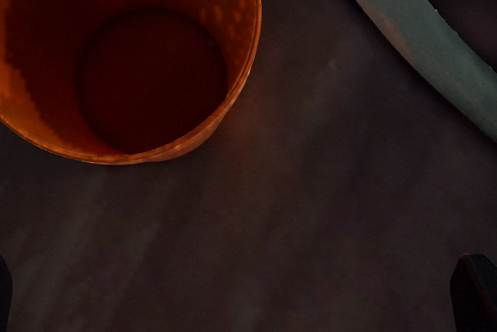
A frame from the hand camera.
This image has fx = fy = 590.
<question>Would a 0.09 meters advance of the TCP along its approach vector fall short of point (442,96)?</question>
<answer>Yep.</answer>
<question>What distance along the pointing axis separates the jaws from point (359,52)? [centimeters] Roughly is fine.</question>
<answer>13 centimeters.</answer>
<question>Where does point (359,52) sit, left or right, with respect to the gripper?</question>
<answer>Right.</answer>
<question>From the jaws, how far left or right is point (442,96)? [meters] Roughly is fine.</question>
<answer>Right 0.08 meters.</answer>
